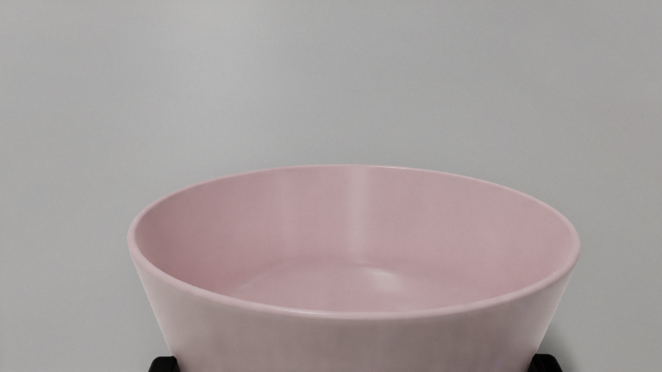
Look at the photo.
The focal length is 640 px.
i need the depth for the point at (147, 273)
I'd say 14.1 cm.
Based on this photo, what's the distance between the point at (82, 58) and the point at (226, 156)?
approx 12.9 cm
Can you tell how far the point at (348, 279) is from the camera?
22.8 cm or so.
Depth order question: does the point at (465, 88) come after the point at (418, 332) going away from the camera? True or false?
true
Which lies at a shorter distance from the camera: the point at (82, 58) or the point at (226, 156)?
That would be the point at (226, 156).
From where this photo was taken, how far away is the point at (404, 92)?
About 34.3 cm from the camera.
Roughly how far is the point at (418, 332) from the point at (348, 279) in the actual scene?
Somewhere around 10.7 cm.
